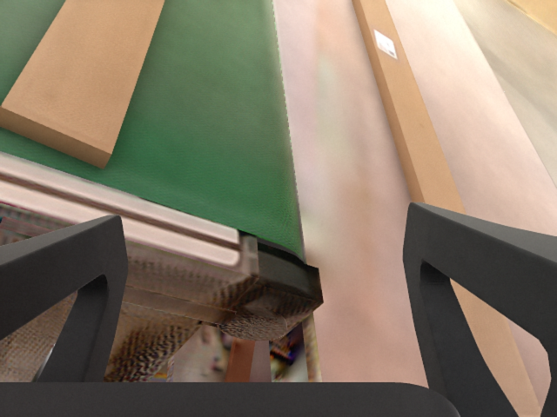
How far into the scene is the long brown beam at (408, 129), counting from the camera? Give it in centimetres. 78.3 centimetres
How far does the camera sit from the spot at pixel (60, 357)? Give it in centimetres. 10.2 centimetres
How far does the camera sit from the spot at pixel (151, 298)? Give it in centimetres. 43.3 centimetres
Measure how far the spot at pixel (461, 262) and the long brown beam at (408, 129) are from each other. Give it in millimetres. 722 millimetres
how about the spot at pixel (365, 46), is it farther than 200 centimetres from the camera no
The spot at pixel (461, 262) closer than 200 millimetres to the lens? yes
